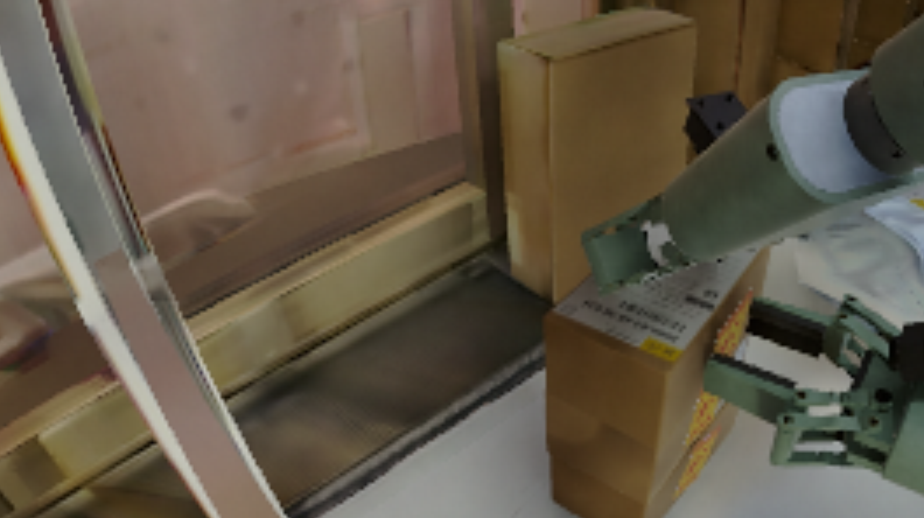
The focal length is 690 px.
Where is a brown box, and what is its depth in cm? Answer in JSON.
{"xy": [607, 446], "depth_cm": 41.0}
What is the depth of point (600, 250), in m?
0.331
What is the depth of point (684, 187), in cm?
26.5
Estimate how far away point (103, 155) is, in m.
0.227
